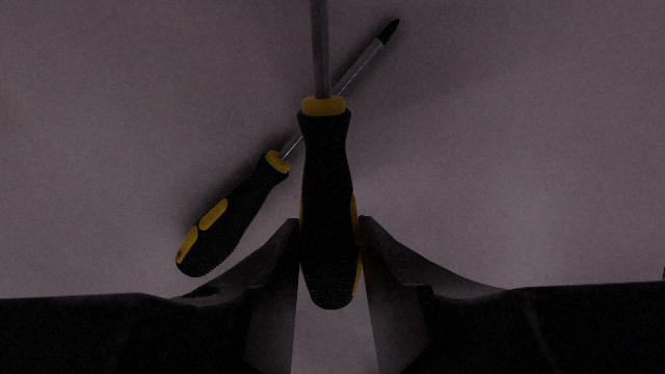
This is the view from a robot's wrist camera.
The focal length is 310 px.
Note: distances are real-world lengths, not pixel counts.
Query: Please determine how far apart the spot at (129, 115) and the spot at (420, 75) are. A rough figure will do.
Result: 18 centimeters
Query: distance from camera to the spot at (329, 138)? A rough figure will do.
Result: 12 centimeters
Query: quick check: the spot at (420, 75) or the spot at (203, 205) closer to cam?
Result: The spot at (420, 75)
